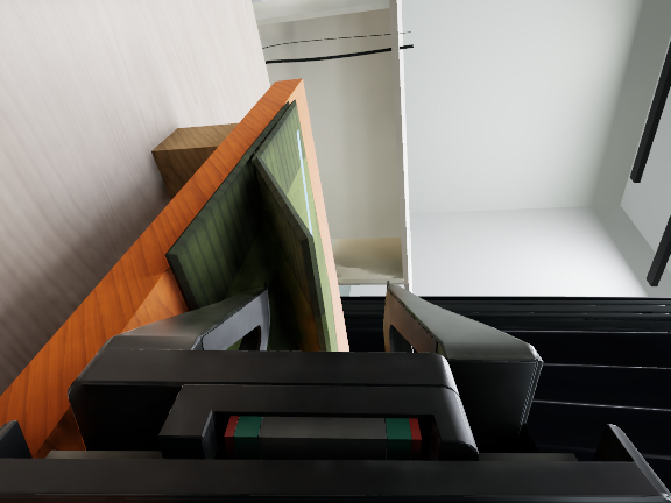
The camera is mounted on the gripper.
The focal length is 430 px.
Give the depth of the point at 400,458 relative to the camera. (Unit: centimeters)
I'd say 6.5 cm.
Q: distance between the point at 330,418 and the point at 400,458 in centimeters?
About 1.2 cm apart.
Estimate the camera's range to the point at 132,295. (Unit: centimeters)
12.3 cm from the camera.
